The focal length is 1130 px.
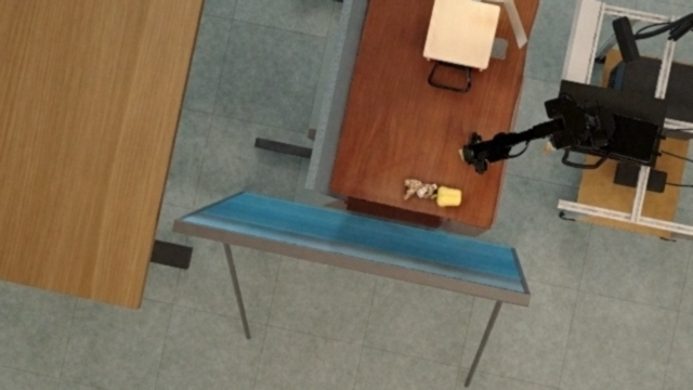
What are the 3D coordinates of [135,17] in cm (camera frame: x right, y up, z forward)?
(-51.7, 43.5, 276.6)

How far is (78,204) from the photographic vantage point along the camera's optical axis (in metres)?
2.763

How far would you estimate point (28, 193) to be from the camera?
2.774 m

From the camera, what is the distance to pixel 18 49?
2.787 m

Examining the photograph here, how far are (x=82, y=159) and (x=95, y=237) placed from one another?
0.638 feet

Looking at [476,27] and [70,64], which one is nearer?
[476,27]

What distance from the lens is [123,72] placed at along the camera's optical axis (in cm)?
276.4

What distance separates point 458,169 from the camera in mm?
2701

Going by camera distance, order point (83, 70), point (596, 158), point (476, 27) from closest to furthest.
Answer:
point (476, 27)
point (83, 70)
point (596, 158)

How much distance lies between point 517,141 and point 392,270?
449mm

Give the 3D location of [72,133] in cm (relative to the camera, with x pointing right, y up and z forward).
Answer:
(-67.5, 15.0, 277.0)

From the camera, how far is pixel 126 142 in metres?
2.758

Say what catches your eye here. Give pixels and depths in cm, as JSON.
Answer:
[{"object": "drawer box", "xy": [465, 31], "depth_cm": 260.8}, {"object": "yellow bell pepper", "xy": [454, 196], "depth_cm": 266.2}, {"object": "spotted leopard plush", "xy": [414, 187], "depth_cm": 268.3}]

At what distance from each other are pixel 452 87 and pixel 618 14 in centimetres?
43.4

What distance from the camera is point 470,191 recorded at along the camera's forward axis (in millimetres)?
2697

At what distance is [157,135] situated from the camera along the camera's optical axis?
2.752 m

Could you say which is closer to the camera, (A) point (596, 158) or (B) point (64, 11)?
(B) point (64, 11)

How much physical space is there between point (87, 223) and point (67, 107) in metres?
0.290
